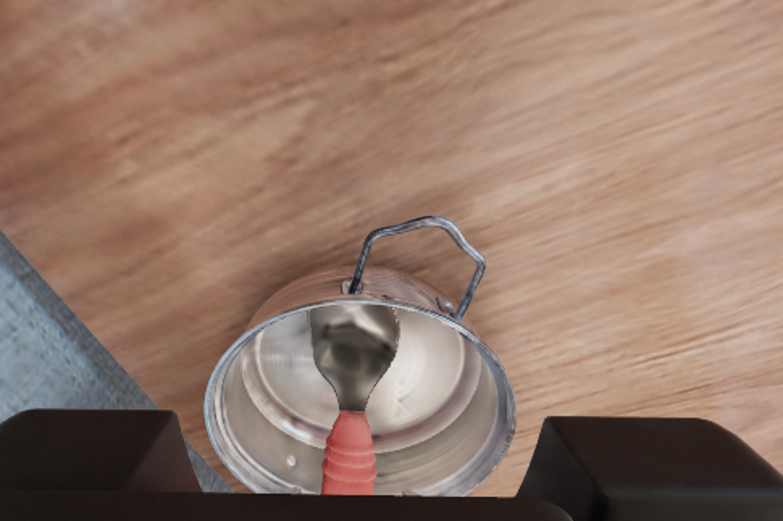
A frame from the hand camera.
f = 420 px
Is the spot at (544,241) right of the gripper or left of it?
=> right
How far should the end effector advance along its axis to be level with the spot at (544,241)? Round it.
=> roughly 1in
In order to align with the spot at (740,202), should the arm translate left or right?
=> right
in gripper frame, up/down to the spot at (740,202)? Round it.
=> 4in up
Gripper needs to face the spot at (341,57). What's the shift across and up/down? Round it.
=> 0in left, 5in up
